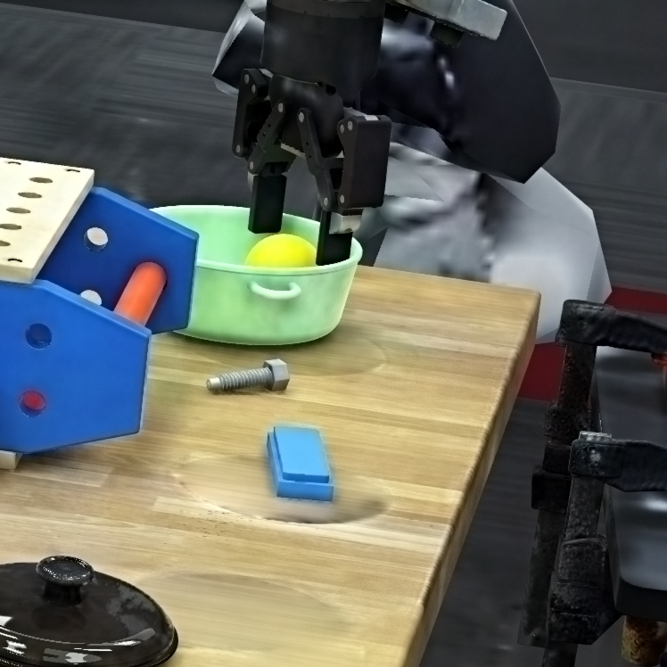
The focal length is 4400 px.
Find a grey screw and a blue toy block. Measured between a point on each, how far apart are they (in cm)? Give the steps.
Grey screw: pixel (278, 374), depth ≈ 269.6 cm
Blue toy block: pixel (293, 473), depth ≈ 250.1 cm
Gap in the image plane ≈ 5.8 cm
Depth gap = 269.6 - 250.1 = 19.5 cm
Straight-line distance = √(gap in the image plane² + depth gap²) = √(5.8² + 19.5²) = 20.3 cm
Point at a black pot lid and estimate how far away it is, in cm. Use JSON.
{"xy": [28, 615], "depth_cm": 220.2}
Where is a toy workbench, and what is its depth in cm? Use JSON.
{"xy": [41, 261], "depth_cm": 249.5}
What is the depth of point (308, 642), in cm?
227.3
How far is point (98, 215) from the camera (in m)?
2.69
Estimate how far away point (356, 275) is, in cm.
298.6
